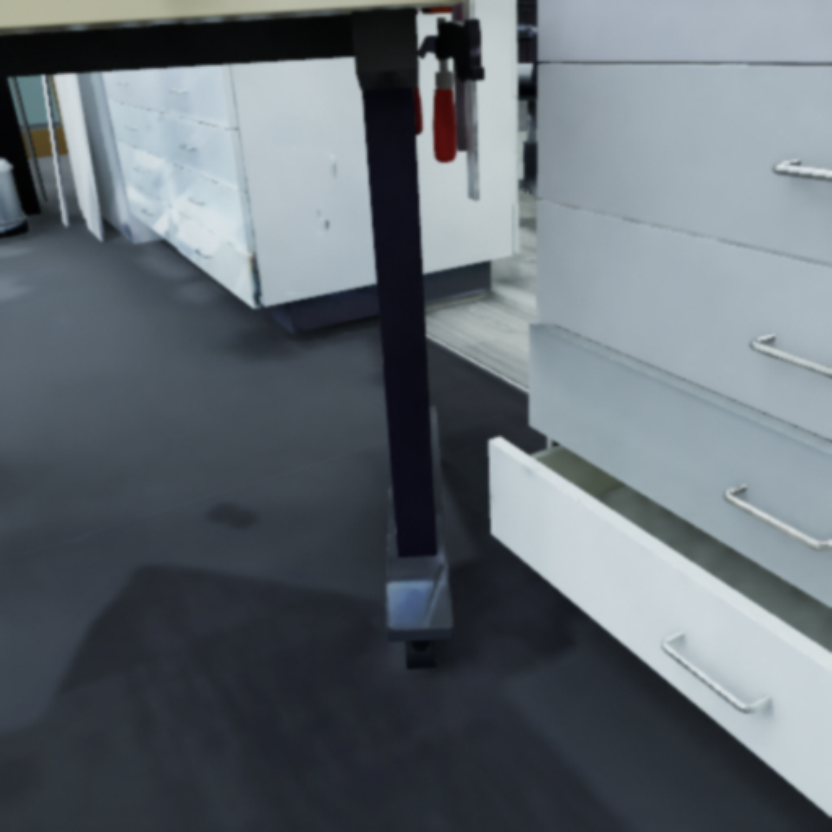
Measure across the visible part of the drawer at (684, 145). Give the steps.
Actual size ≈ 14.2 cm
Edges: (684, 63), (684, 230)
Apparent size = 230 − 63 = 167 px
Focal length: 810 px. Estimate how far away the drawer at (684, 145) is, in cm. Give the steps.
Depth = focal length × actual size / apparent size = 810 × 14.2 / 167 = 68.9 cm
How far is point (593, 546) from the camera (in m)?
0.870
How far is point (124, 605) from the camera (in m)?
1.172
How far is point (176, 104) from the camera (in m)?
2.203
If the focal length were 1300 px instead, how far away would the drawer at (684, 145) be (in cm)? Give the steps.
Depth = focal length × actual size / apparent size = 1300 × 14.2 / 167 = 110.5 cm
